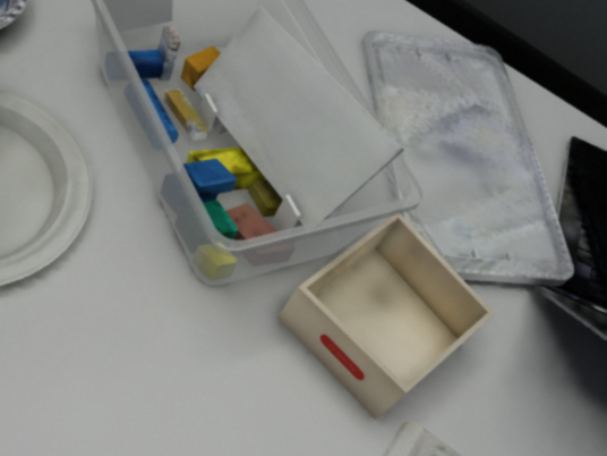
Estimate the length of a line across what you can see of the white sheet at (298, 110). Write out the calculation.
Physical size: about 10.9 cm
Edge pixels: (250, 158), (332, 77)
Size in the image = sqrt((332 - 250)^2 + (158 - 77)^2) = 115 px
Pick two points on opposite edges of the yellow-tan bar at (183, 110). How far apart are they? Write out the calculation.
Physical size: about 6.4 cm
Edge pixels: (168, 89), (204, 139)
Size in the image = sqrt((204 - 168)^2 + (139 - 89)^2) = 62 px
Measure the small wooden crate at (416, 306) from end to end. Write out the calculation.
Physical size: about 15.0 cm
Edge pixels: (326, 368), (441, 257)
Size in the image = sqrt((441 - 326)^2 + (368 - 257)^2) = 160 px
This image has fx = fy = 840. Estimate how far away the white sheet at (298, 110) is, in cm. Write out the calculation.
Distance from the camera = focal length * physical size / size in the image = 840 * 10.9 / 115 = 79.6 cm
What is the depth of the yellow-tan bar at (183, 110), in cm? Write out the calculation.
Distance from the camera = focal length * physical size / size in the image = 840 * 6.4 / 62 = 86.7 cm
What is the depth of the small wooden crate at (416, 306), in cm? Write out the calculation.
Distance from the camera = focal length * physical size / size in the image = 840 * 15.0 / 160 = 78.8 cm
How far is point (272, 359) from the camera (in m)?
0.744
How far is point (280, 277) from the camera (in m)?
0.792
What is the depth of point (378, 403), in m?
0.719
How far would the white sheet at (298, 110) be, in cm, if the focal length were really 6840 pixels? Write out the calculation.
Distance from the camera = focal length * physical size / size in the image = 6840 * 10.9 / 115 = 648.3 cm
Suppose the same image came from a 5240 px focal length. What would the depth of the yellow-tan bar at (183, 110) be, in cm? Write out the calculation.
Distance from the camera = focal length * physical size / size in the image = 5240 * 6.4 / 62 = 540.9 cm
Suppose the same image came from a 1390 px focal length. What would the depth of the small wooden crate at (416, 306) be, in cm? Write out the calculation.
Distance from the camera = focal length * physical size / size in the image = 1390 * 15.0 / 160 = 130.3 cm
